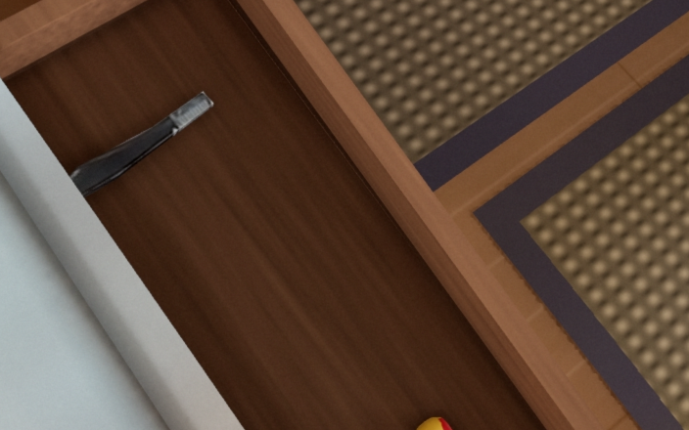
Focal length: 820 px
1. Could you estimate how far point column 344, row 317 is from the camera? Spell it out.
Three hundred seventy-nine millimetres
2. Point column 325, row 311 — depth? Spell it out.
Three hundred seventy-eight millimetres
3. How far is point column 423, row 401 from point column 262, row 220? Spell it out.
One hundred twelve millimetres
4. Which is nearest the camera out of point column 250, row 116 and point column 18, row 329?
Point column 18, row 329
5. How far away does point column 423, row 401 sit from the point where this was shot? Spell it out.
Three hundred seventy-eight millimetres
